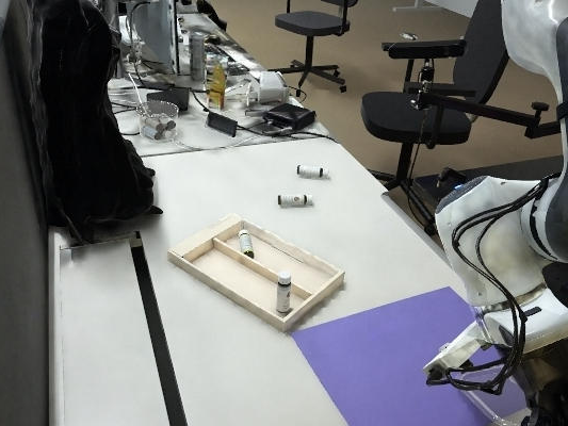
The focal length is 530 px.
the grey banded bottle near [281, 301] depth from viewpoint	0.897m.
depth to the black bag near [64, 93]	0.889m.
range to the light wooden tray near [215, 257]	1.037m.
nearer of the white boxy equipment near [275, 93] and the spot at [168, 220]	The spot at [168, 220].
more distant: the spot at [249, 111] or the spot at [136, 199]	The spot at [249, 111].
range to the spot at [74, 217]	1.002m.
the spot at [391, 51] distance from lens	1.182m.
